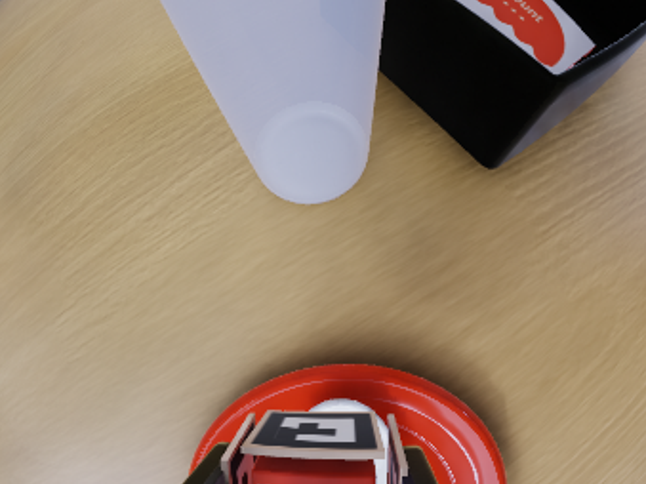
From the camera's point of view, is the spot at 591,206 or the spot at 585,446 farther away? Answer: The spot at 591,206
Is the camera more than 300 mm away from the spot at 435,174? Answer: No
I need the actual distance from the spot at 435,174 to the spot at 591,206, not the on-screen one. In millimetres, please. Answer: Roughly 85 mm
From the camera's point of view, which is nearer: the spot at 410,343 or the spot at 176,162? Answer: The spot at 410,343
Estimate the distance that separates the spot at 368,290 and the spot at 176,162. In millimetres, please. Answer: Roughly 112 mm
